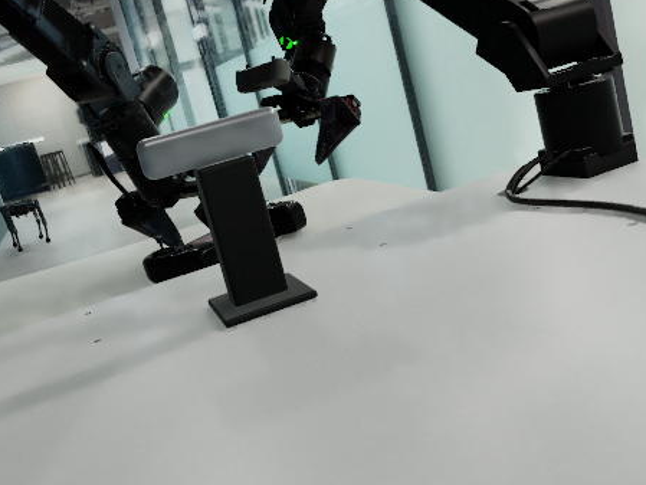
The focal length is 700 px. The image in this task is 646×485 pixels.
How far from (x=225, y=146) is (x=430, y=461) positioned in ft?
0.812

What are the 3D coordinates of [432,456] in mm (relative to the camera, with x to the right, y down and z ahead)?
(37, 72, 243)

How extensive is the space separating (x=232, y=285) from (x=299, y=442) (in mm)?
177

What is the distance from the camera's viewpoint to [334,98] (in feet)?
2.802

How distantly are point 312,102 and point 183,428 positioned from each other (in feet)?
2.185

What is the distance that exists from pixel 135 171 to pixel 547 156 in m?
0.443

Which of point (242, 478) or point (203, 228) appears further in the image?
point (203, 228)

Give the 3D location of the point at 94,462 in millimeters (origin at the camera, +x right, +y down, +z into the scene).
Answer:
(-96, 92, 297)

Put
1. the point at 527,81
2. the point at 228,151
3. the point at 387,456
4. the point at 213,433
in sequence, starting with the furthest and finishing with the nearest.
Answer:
the point at 527,81 > the point at 228,151 > the point at 213,433 > the point at 387,456

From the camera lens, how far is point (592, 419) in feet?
0.795

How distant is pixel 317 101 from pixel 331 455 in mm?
672

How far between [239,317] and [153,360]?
56 millimetres

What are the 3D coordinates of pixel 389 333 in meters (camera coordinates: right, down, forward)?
(0.033, 0.045, 0.355)

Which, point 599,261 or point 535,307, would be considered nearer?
point 535,307

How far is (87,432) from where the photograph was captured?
0.327 meters

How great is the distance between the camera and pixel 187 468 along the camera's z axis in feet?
0.899

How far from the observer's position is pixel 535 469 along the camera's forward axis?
0.223 m

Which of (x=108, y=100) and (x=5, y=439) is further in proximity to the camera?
(x=108, y=100)

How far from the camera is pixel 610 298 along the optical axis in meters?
0.332

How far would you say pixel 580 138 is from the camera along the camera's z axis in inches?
21.90

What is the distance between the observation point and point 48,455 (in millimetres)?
314

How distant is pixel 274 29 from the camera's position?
975 millimetres

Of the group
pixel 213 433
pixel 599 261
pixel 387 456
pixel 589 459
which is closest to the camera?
pixel 589 459
